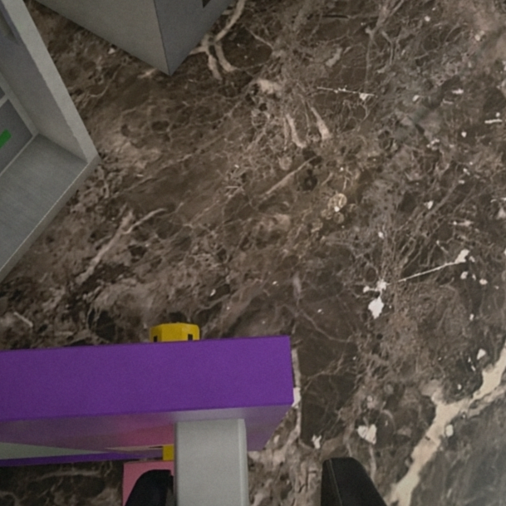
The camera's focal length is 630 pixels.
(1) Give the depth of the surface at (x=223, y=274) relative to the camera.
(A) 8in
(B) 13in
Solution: (B) 13in
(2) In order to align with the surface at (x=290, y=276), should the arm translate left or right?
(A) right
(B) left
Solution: (A) right
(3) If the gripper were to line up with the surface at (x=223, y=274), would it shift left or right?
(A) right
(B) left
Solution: (B) left
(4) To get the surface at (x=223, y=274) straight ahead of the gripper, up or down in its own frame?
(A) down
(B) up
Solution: (A) down
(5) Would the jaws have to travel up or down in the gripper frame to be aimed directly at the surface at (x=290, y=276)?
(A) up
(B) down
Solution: (B) down
